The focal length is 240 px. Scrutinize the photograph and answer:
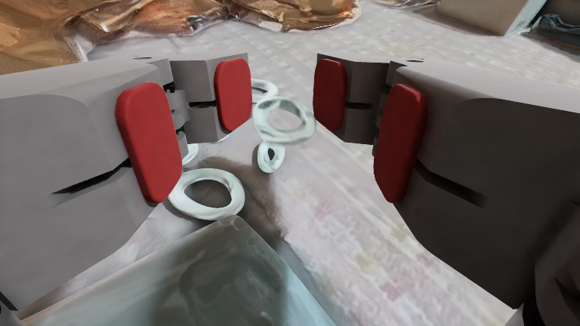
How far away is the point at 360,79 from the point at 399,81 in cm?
3.0

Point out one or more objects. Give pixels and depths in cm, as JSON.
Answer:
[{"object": "white ring", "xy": [264, 108], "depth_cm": 14.2}]

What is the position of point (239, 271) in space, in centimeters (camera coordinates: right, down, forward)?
(-2.4, 5.2, 11.6)

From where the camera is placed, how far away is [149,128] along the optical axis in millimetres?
61

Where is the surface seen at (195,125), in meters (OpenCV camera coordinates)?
(-0.040, -0.016, 0.103)

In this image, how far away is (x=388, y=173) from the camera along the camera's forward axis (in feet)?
0.223

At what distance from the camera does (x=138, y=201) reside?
6.0 centimetres

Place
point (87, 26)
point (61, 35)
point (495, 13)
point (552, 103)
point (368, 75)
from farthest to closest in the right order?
1. point (495, 13)
2. point (87, 26)
3. point (61, 35)
4. point (368, 75)
5. point (552, 103)

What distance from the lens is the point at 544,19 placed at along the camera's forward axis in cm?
34.5

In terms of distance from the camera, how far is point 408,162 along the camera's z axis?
2.28 inches

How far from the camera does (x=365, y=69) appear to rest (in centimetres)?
9.3

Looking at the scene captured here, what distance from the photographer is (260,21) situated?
355 millimetres

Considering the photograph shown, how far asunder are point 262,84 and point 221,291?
19.3cm

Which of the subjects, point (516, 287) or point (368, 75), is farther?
point (368, 75)

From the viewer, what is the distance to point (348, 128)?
0.106m

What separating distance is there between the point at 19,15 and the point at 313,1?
0.358m

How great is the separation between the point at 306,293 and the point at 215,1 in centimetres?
44.8

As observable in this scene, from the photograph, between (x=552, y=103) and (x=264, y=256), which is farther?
(x=264, y=256)
